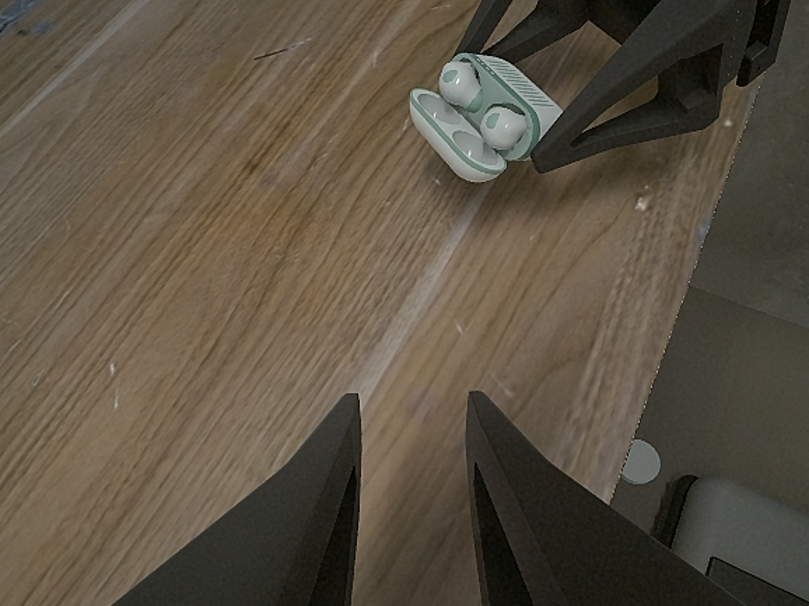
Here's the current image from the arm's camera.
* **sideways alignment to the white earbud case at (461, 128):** 23 millimeters right
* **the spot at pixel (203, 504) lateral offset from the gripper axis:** 86 millimeters left
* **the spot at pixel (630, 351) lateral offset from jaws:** 98 millimeters right
